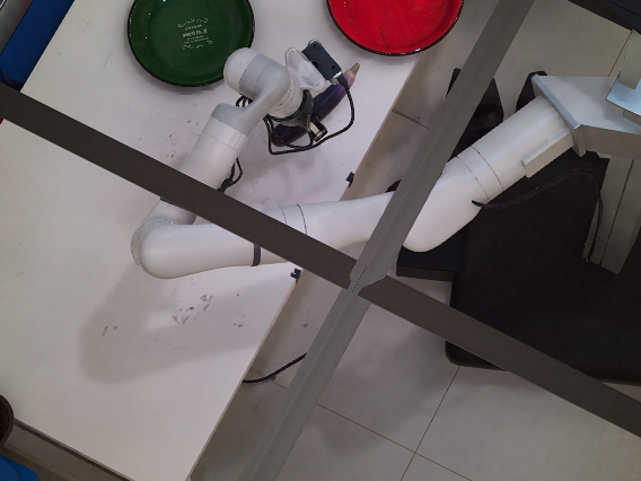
Question: How far does point (632, 117) lie from the point of view of this shot?
Answer: 4.16 m

Question: Camera-to-point (24, 427) range?
Answer: 4.95 m

Question: From the camera, how far is point (491, 193)?
Answer: 4.20 m

Question: What's the range from the camera to point (18, 66)?
Answer: 4.81 m

Question: So how far is point (491, 193) from point (632, 117)?
Answer: 0.26 m

